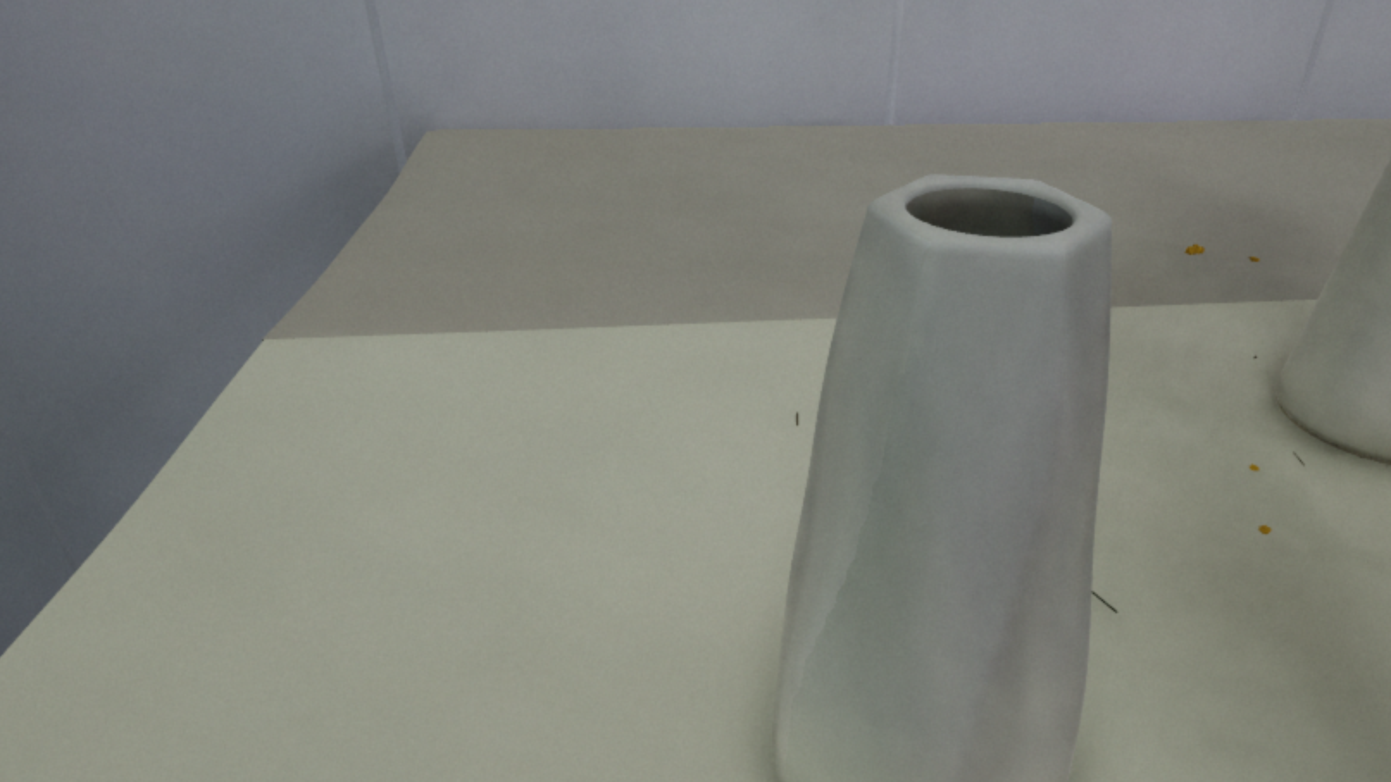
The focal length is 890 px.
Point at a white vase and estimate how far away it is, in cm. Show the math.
Position in the image: (952, 750)
Opposite edges: (803, 505), (1094, 537)
Span in the image = √((1094 − 803)² + (537 − 505)²) = 293 px
Actual span ≈ 6.1 cm
Distance from the camera = focal length × actual span / span in the image = 890 × 6.1 / 293 = 18.5 cm
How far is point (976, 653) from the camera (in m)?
0.18
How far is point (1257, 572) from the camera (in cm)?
29.7
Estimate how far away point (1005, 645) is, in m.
0.18
